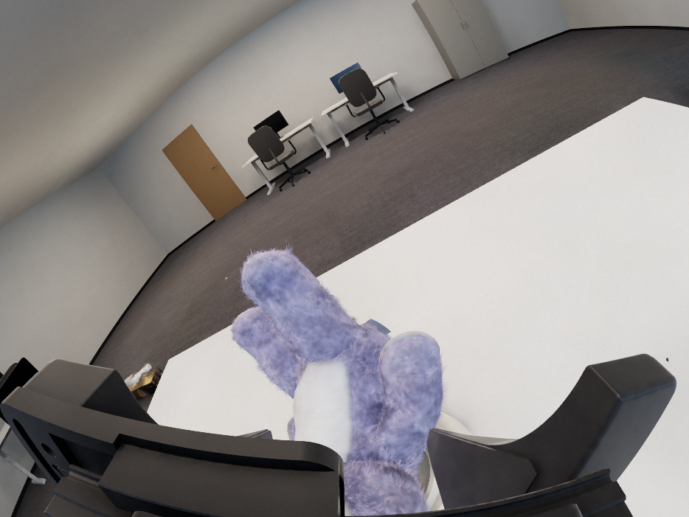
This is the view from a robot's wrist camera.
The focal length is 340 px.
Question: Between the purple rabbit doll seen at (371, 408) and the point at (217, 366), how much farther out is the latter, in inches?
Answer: 16.1 in

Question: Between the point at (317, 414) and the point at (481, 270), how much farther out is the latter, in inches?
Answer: 8.8 in

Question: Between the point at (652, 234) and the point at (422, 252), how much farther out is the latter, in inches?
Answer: 10.3 in

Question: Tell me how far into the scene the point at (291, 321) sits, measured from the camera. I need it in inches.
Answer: 9.8 in

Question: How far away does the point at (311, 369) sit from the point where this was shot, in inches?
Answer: 9.8 in

